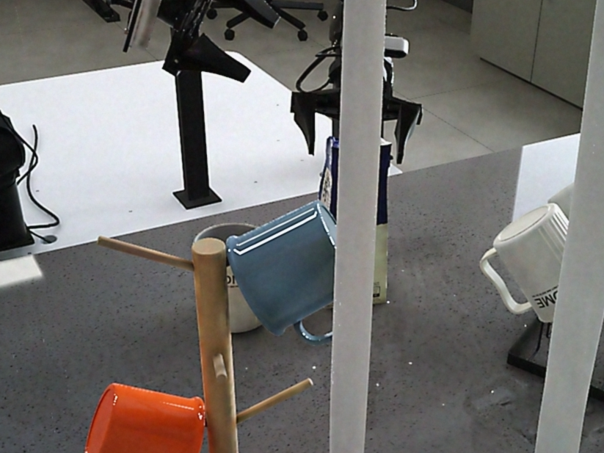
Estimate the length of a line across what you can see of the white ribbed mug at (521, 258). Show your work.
Actual size ≈ 10.9 cm
Endpoints: (513, 313), (529, 211)
Apparent size = sqrt((529 - 513)^2 + (313 - 211)^2) = 103 px
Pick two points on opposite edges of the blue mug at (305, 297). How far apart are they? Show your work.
Actual size ≈ 9.1 cm
Endpoints: (273, 220), (325, 343)
Apparent size = sqrt((325 - 273)^2 + (343 - 220)^2) = 134 px
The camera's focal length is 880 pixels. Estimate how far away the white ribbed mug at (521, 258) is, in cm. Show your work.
Distance from the camera = focal length * actual size / apparent size = 880 * 10.9 / 103 = 93.1 cm
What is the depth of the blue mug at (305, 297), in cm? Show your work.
Distance from the camera = focal length * actual size / apparent size = 880 * 9.1 / 134 = 59.8 cm
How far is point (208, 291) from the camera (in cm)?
57.0
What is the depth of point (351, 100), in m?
0.420
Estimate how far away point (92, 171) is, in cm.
144.8
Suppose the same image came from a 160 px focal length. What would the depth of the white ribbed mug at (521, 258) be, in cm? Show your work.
Distance from the camera = focal length * actual size / apparent size = 160 * 10.9 / 103 = 16.9 cm
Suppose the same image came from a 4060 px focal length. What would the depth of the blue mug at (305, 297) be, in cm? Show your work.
Distance from the camera = focal length * actual size / apparent size = 4060 * 9.1 / 134 = 275.7 cm
